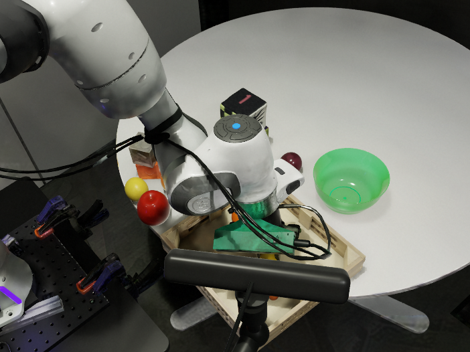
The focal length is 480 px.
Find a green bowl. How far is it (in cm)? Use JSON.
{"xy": [359, 180], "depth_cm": 107.9}
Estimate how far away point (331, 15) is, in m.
1.479
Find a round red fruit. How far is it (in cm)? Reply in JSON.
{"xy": [159, 207], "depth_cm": 105.4}
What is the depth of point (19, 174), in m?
2.085
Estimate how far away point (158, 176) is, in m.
1.176
